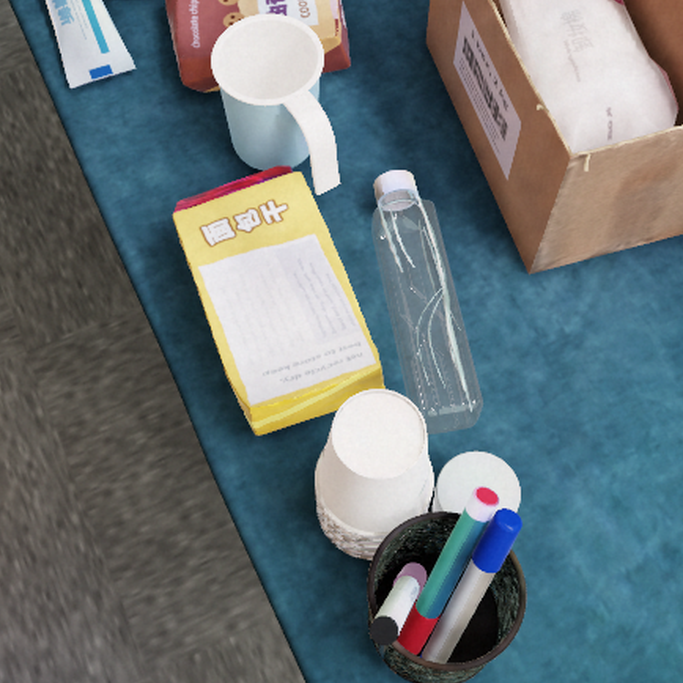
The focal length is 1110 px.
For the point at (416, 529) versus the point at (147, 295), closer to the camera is the point at (416, 529).
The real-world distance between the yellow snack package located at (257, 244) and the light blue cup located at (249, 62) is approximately 157 millimetres.
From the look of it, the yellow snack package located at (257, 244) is 763 millimetres from the camera.
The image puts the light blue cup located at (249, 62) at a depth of 827 millimetres.
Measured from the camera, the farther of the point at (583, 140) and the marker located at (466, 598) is the point at (583, 140).
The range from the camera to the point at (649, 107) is 768 millimetres.
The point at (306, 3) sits 874 millimetres from the camera.
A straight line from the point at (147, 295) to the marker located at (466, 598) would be 326 millimetres long.
